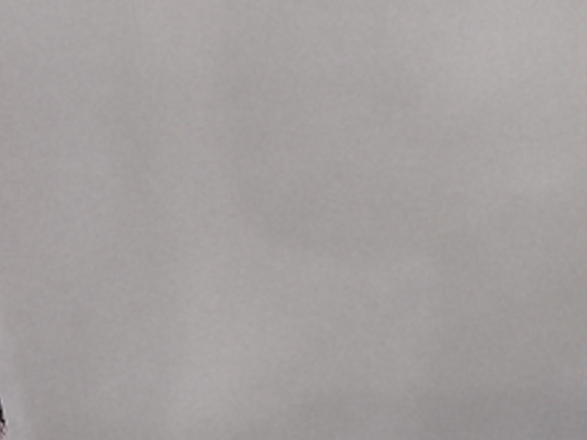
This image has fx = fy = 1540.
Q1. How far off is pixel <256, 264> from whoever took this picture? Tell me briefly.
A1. Roughly 9.5 cm from the viewpoint.

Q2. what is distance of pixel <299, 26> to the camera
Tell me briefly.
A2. 8.4 cm, roughly.

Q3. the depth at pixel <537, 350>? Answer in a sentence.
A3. It's roughly 9.8 cm from the lens.

